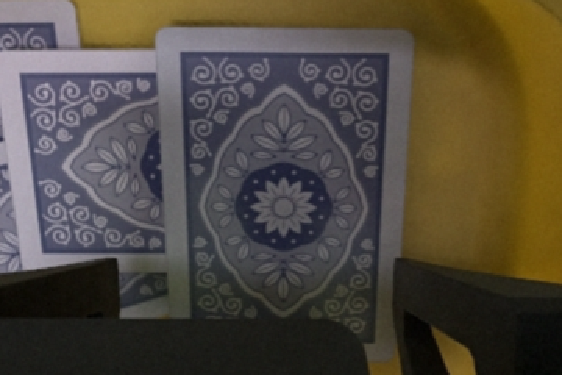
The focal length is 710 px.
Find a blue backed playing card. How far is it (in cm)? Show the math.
Pixel: (58, 160)
Endpoints: (8, 165), (160, 157)
Span in the image = √((160 − 8)² + (165 − 157)²) = 152 px
Actual span ≈ 3.6 cm
Depth = focal length × actual span / span in the image = 710 × 3.6 / 152 = 16.8 cm
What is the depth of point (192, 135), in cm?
16.2
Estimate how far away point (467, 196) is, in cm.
16.8
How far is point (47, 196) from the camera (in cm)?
17.0
